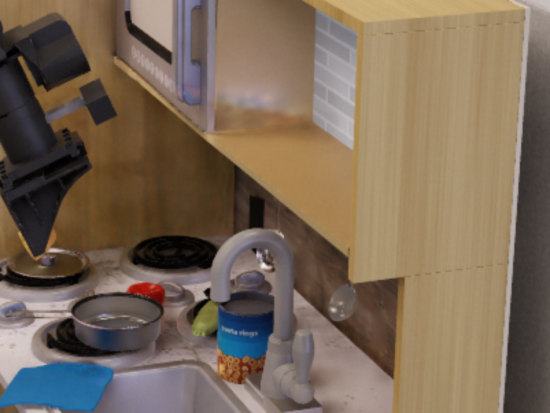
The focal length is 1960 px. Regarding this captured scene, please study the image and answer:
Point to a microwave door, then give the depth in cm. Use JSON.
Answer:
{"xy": [152, 4], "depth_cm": 220.1}

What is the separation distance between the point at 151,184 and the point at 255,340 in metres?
0.432

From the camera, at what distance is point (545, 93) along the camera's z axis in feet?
6.146

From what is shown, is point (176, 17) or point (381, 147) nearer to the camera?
point (381, 147)

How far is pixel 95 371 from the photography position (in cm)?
204.4

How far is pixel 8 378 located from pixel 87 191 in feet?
1.266

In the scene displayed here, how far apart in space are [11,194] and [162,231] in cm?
38.6

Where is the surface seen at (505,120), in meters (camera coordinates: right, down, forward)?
(0.204, -0.077, 1.747)

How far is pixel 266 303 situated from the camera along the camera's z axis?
206.2 cm

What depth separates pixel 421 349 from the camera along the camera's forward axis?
70.53 inches

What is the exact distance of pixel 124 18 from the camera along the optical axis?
2282 mm

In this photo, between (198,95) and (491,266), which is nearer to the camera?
(491,266)

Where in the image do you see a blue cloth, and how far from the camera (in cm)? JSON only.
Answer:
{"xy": [81, 379], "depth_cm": 202.8}

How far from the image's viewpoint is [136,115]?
2.362 m

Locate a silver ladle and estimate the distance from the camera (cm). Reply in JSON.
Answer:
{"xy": [339, 309], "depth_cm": 206.5}

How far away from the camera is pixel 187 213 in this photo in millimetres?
2430

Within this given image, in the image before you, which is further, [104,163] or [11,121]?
[104,163]

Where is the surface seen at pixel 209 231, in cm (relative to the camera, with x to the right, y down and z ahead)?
(-8.2, 3.1, 245.0)

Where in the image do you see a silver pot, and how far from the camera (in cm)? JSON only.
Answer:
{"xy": [137, 320], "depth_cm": 214.0}

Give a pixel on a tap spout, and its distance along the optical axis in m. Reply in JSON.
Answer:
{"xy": [224, 264], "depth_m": 1.908}

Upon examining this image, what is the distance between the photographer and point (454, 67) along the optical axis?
5.609 feet

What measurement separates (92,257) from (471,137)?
0.758 metres

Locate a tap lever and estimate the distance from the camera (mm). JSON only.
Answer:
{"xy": [306, 358], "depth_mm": 1917}
